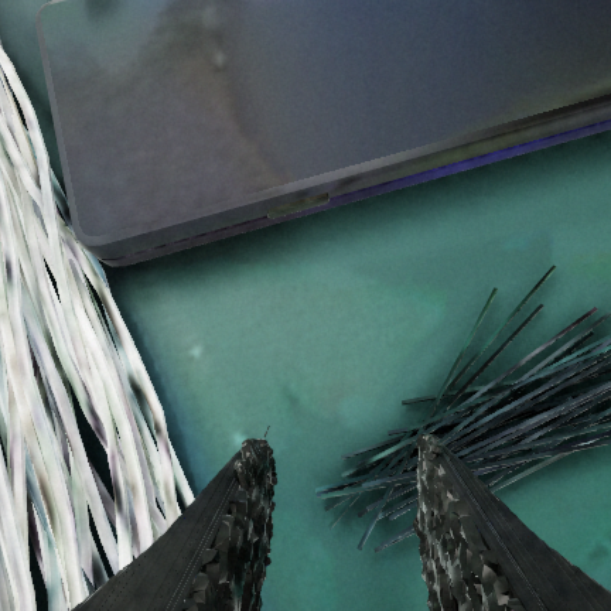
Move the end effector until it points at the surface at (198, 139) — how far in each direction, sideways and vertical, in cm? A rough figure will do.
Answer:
5 cm to the left and 4 cm up to line up with the surface at (198, 139).
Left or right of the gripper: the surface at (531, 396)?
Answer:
For the surface at (531, 396), it's right.
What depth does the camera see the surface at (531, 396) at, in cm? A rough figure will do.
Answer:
The surface at (531, 396) sits about 16 cm away.
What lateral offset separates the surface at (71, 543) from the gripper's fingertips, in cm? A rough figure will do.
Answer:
Roughly 7 cm to the left for the surface at (71, 543).
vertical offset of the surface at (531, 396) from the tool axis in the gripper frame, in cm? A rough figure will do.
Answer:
In the gripper's own frame, the vertical correction needed to align with the surface at (531, 396) is 3 cm down.
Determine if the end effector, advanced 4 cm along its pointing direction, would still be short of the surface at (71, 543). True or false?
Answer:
False.
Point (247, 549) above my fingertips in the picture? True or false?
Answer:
False.
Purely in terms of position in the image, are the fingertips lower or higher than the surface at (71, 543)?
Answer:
In the image, the fingertips appear higher than the surface at (71, 543).
